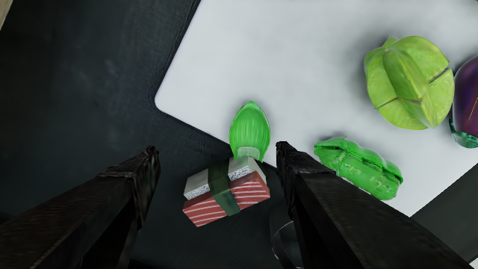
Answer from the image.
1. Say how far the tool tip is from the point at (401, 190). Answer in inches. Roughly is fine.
9 in.
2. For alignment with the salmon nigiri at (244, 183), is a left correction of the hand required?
No.
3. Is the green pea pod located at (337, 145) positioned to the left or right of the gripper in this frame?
Right.
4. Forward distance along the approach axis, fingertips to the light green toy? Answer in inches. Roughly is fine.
3 in.
